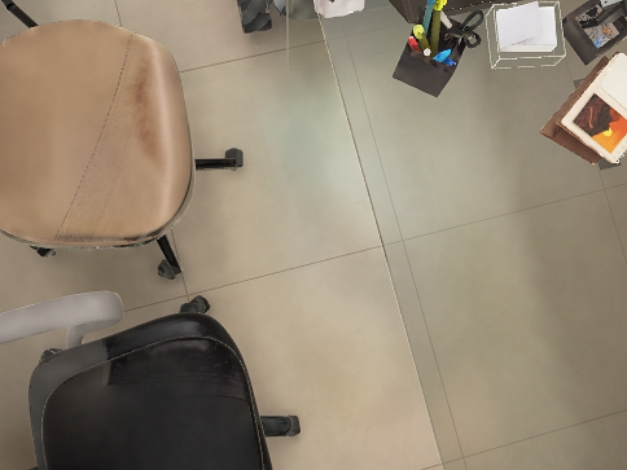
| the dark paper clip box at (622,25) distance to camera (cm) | 98.7 |
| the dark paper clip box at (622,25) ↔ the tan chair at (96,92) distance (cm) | 92.0 |
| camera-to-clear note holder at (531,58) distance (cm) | 97.9 |
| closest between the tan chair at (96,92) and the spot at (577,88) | spot at (577,88) |
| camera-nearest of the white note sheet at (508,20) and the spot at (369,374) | white note sheet at (508,20) |
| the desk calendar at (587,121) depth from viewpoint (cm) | 95.2 |
